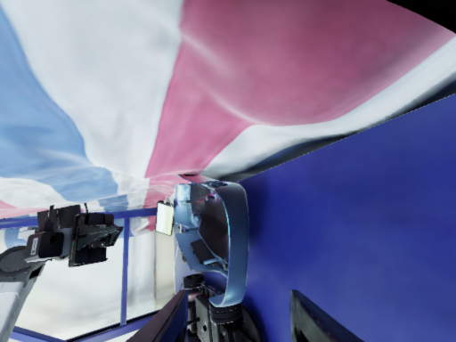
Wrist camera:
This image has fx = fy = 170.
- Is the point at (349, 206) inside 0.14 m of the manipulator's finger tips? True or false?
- true
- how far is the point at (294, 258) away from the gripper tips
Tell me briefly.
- Something like 0.093 m.
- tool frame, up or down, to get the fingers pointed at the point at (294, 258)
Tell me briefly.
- You'd move down.
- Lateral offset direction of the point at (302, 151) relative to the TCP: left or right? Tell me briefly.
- Should be right.
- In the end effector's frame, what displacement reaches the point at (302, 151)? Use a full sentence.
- Go 0.088 m to the right, 0.071 m up and 0.143 m forward.
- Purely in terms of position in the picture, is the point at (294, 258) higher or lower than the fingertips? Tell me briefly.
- In the picture, the point at (294, 258) appears higher than the fingertips.
